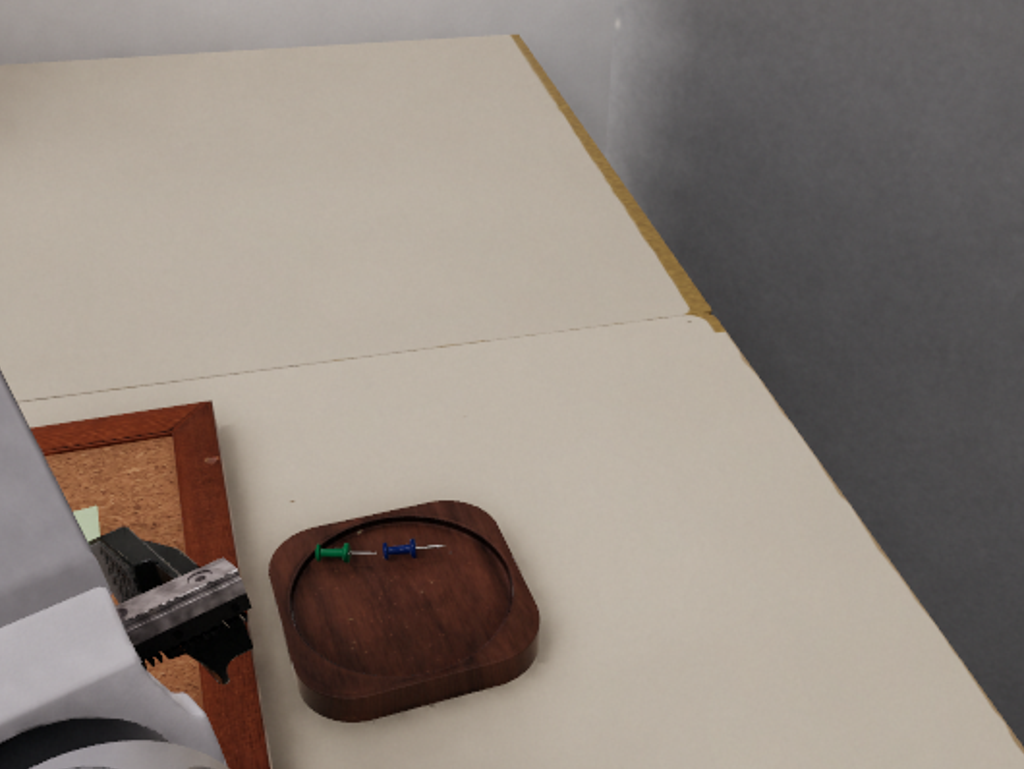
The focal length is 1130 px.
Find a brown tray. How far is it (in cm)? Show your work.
Location: (437, 630)
Edge pixels: (284, 639), (522, 575)
Apparent span = √((522 − 284)² + (639 − 575)²) = 246 px
Actual span ≈ 9.1 cm
Distance from the camera = focal length × actual span / apparent span = 1130 × 9.1 / 246 = 41.8 cm
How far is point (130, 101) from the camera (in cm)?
74.9
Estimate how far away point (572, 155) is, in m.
0.725
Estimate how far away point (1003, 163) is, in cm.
79.7
